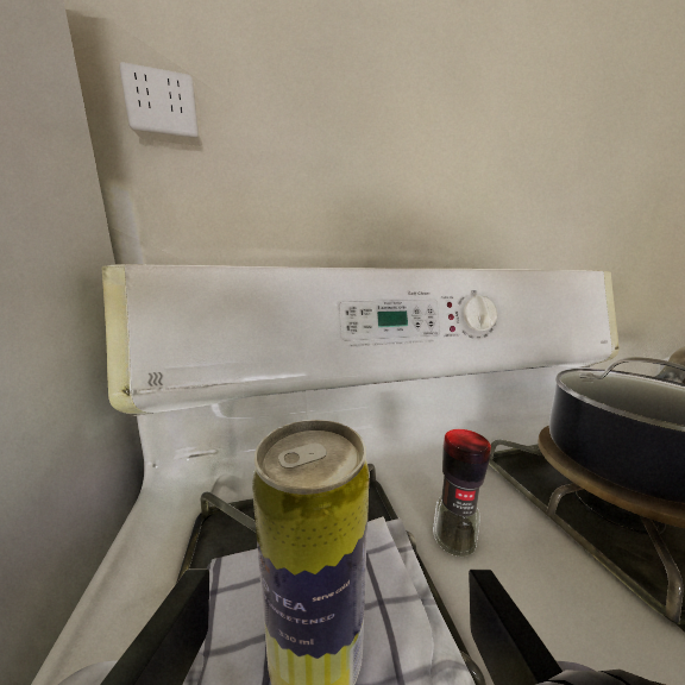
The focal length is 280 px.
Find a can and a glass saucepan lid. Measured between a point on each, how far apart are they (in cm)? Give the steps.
Can: pixel (314, 552), depth ≈ 11.7 cm
Glass saucepan lid: pixel (588, 384), depth ≈ 33.9 cm
Offset across the image ≈ 31.0 cm
Depth offset = 33.9 - 11.7 = 22.2 cm
Distance = sqrt(offset across the image^2 + depth offset^2) = sqrt(31.0^2 + 22.2^2) = 38.1 cm
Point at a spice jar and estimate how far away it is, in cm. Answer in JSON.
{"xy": [465, 516], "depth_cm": 26.7}
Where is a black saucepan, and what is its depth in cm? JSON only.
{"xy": [677, 454], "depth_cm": 26.2}
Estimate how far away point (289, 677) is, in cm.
13.9
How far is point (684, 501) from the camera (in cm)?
27.1
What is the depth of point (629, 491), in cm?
29.6
